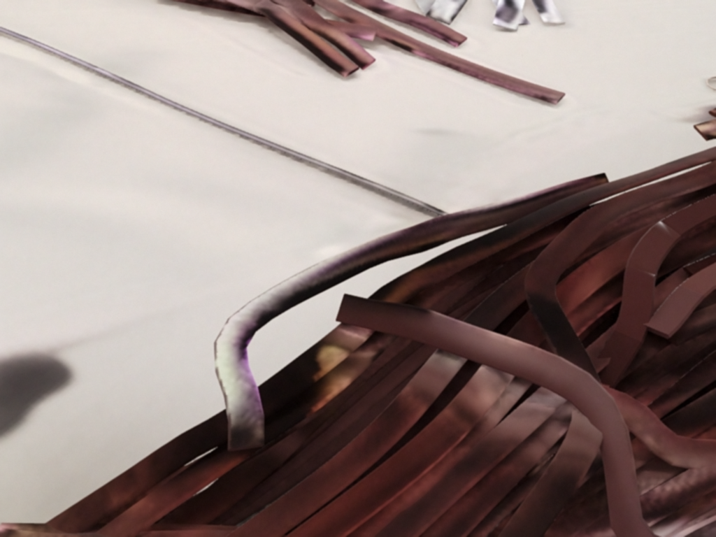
[request] Determine the distance from the strap at (280, 15) to the spot at pixel (281, 284). Measure in cm. Roughly is fine.
[reply] 45 centimetres.
[request] How far away from the viewer does the thin strip at (133, 86) sit? Measure in cm. Roughly is fine.
[reply] 93 centimetres.
[request] Let me know whether the spot at pixel (670, 526) is farther from the camera than 100 centimetres. (Y/N)
[reply] N.
[request] Work out how far the spot at pixel (631, 478) is from the camera's viewpoint. Measure in cm. Roughly is fine.
[reply] 56 centimetres.
